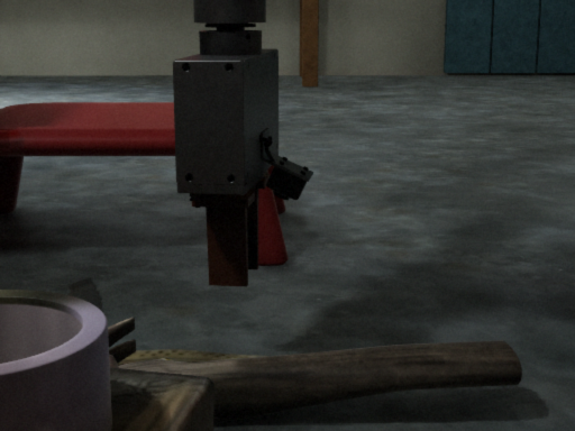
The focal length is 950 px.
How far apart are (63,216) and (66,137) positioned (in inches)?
10.41

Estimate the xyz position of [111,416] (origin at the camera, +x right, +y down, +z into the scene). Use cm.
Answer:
(-7.1, 8.1, 38.3)

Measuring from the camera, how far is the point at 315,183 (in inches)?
54.55

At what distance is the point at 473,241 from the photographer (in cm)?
106.6

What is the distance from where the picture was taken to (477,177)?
142.7 centimetres

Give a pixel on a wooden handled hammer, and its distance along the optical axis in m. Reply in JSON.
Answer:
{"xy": [358, 374], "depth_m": 0.606}

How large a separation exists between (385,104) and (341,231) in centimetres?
125.9

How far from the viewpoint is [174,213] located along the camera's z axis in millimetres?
1199

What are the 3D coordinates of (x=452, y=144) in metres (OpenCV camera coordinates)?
(0.300, -0.130, 1.736)

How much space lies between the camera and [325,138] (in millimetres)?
1801

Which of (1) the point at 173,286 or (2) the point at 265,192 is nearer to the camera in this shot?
(1) the point at 173,286

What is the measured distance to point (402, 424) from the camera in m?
0.619

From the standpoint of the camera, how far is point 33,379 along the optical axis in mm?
331

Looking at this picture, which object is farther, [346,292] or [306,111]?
[306,111]

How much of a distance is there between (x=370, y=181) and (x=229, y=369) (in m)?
0.821

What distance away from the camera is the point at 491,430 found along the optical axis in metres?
0.611

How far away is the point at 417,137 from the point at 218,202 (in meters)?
1.237

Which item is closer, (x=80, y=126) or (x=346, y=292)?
(x=346, y=292)
